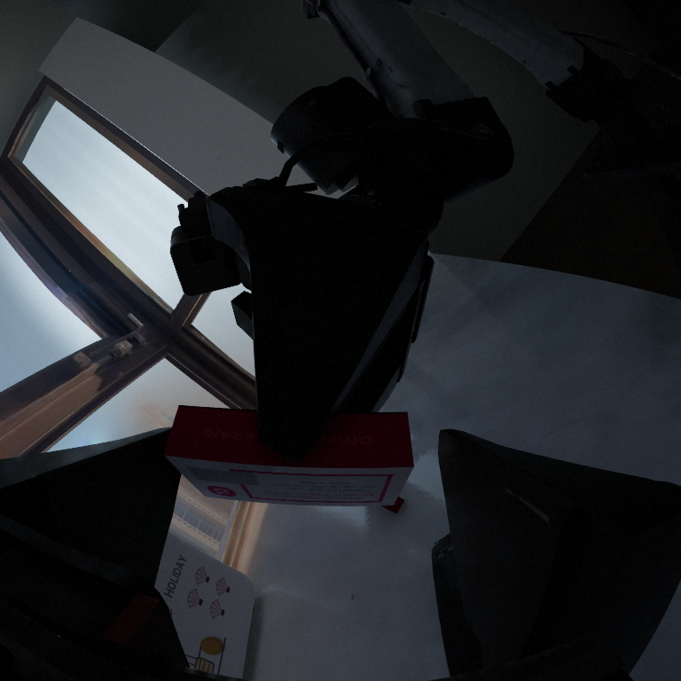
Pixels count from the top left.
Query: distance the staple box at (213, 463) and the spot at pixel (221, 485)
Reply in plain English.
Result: The staple box at (213, 463) and the spot at pixel (221, 485) sit about 2 centimeters from each other.
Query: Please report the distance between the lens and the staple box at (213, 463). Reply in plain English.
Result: The staple box at (213, 463) has a depth from the camera of 8 centimeters.
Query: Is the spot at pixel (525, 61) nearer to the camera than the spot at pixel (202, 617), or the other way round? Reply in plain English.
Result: Of the two, the spot at pixel (202, 617) and the spot at pixel (525, 61), the one nearest the camera is the spot at pixel (525, 61).
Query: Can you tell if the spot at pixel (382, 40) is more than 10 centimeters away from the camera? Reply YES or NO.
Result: YES
